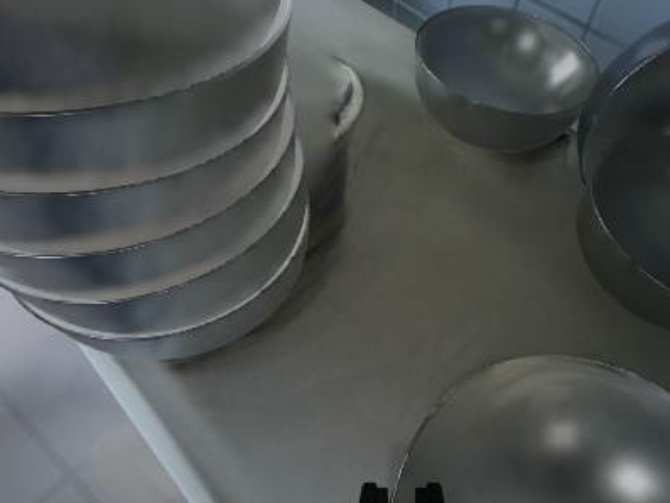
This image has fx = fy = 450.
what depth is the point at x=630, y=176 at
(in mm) 239 mm
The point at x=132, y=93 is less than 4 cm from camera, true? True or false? false
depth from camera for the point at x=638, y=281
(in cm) 18.0 cm
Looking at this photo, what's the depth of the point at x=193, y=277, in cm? 15.0 cm
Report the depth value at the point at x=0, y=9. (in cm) 7.8 cm
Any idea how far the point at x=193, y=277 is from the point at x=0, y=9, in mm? 85 mm
